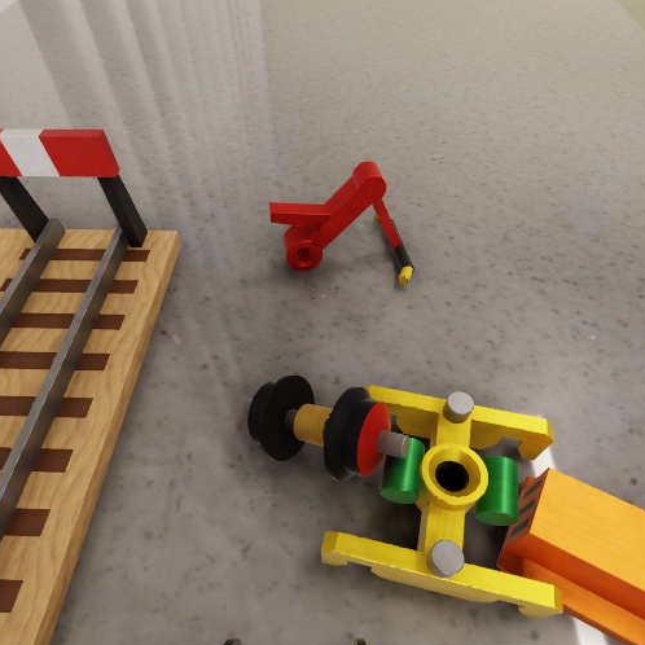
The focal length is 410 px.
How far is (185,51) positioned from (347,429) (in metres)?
0.412

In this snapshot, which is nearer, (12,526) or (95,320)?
(12,526)

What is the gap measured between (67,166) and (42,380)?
0.089 meters

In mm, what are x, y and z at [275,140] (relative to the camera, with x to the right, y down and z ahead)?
(-33, -111, 310)

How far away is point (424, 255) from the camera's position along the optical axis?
227mm

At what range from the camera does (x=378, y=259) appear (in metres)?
0.226

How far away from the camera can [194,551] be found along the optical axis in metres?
0.124

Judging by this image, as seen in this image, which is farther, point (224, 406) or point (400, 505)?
point (224, 406)

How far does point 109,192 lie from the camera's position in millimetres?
199

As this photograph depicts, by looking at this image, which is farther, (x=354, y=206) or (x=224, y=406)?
(x=354, y=206)

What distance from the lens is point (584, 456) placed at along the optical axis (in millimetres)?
148

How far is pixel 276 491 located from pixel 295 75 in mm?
344

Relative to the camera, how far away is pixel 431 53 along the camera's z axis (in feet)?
1.334

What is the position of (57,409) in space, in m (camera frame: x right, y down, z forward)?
(-0.102, 0.037, 0.153)

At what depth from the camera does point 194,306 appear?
203mm

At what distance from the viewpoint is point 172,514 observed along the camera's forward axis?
133mm

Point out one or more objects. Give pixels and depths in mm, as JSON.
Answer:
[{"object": "orange block", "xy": [589, 558], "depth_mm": 101}, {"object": "pantograph", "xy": [351, 201], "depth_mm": 197}]

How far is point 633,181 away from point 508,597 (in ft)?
0.874
